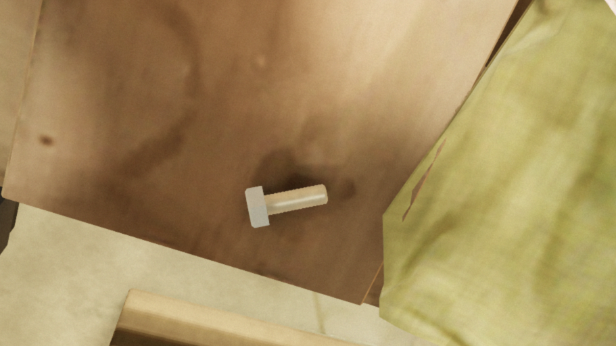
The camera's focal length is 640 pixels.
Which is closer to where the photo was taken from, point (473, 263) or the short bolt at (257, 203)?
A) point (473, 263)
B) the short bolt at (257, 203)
B
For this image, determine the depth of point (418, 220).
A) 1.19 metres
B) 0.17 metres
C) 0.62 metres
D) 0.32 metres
B
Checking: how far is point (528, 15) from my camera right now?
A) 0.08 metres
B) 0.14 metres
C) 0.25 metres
B
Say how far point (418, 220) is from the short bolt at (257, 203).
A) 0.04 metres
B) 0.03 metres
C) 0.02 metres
A
